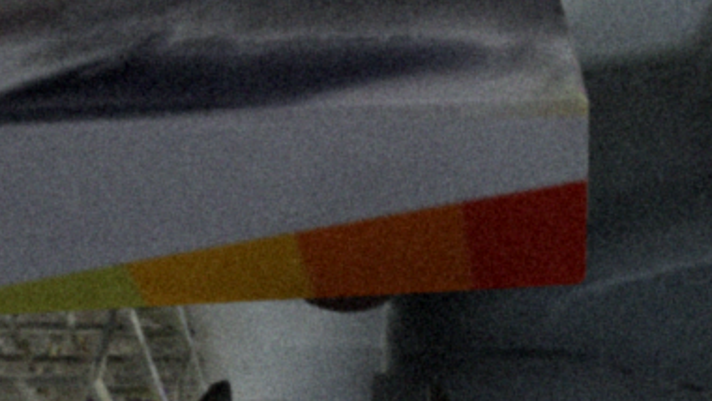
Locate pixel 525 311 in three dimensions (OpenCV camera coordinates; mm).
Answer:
(39, 25, 178)

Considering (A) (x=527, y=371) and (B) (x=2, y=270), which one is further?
(A) (x=527, y=371)

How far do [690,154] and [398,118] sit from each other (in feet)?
0.276

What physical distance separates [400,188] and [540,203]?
19mm

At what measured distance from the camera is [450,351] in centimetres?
18.5

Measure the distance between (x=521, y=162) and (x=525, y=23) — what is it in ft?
0.062

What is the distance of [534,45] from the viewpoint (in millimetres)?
100

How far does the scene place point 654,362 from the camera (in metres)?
0.187

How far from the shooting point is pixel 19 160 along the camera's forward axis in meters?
0.108

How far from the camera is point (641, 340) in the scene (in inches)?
7.19

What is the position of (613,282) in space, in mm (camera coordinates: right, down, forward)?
(58, 18, 172)

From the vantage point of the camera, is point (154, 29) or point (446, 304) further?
point (446, 304)

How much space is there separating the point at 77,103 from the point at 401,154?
1.66 inches

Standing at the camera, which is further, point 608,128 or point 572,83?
point 608,128

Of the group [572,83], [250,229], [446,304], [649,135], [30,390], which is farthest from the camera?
[30,390]

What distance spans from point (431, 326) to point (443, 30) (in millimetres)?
93

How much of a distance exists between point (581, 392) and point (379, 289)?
3.09 inches

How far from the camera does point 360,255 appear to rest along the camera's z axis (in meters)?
0.117

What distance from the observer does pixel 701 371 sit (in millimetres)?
189

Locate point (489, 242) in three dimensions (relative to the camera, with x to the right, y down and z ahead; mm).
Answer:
(19, 6, 112)

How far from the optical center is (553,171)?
0.102 metres

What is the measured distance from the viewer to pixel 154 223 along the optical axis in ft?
0.379

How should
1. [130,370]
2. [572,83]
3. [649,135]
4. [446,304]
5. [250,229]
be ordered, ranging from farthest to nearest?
[130,370] > [446,304] > [649,135] > [250,229] > [572,83]
